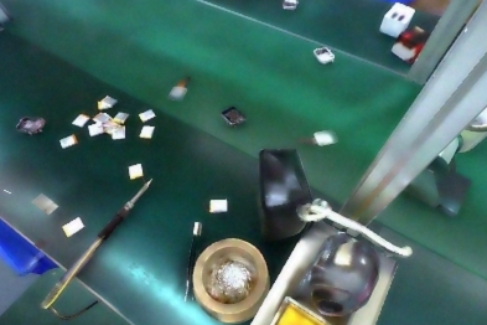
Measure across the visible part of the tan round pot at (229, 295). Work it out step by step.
Actual size ≈ 10.8 cm
Edges: (231, 238), (231, 323)
Apparent size = 323 − 238 = 85 px
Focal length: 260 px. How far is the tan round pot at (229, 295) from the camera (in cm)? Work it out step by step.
Depth = focal length × actual size / apparent size = 260 × 10.8 / 85 = 33.0 cm
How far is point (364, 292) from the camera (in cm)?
20.7
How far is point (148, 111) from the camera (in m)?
0.53
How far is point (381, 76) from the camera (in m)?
0.58
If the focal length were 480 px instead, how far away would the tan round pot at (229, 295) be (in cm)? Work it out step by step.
Depth = focal length × actual size / apparent size = 480 × 10.8 / 85 = 61.0 cm
